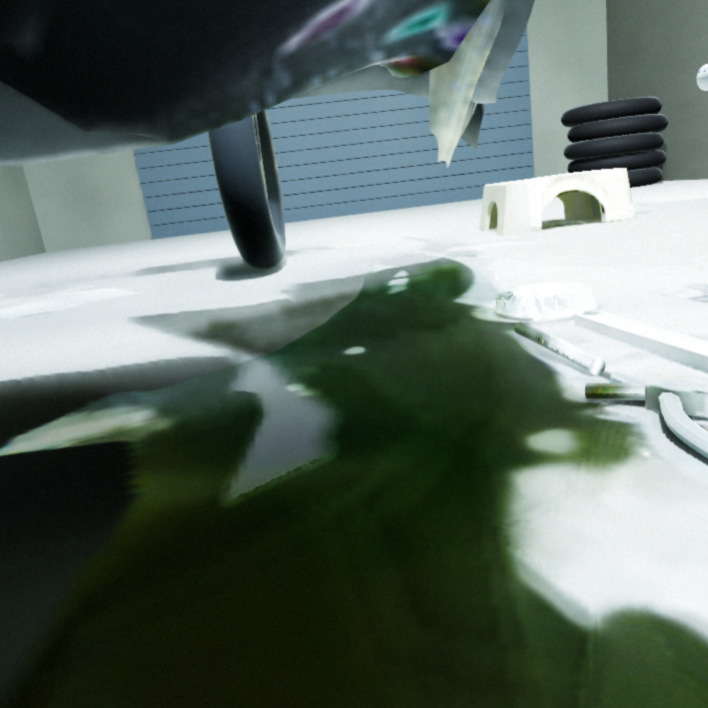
The estimated distance from the surface at [249, 132] to the pliers seen at [699, 400] is 40 inches.
In this image, the depth of the surface at [542, 332] is roughly 20 inches.
From the viewpoint of this photo, the pliers seen at [699, 400] is 13 inches away.
The depth of the surface at [142, 131] is 9 inches.
The distance from the camera to the surface at [228, 36] is 8 inches.
The camera is separated from the surface at [459, 106] by 23 inches.
Of the surface at [249, 132] and the surface at [692, 350], the shallower in depth is the surface at [692, 350].
From where the picture was taken, the surface at [273, 62] is about 9 inches away.
